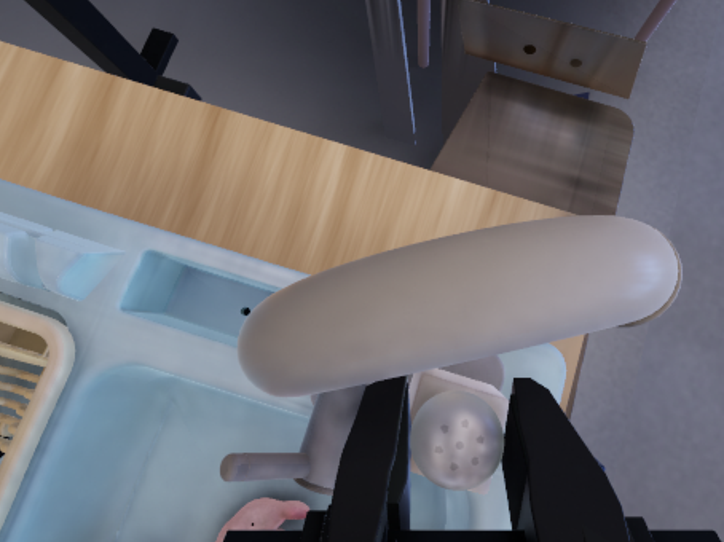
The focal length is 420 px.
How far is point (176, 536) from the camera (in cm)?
25.0
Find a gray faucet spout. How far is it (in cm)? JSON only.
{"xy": [310, 349], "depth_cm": 6.0}
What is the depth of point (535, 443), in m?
0.095
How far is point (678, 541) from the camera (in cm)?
8.5
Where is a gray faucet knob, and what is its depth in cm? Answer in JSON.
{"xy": [302, 467], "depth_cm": 15.2}
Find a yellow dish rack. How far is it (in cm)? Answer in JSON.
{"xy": [13, 330], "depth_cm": 24.7}
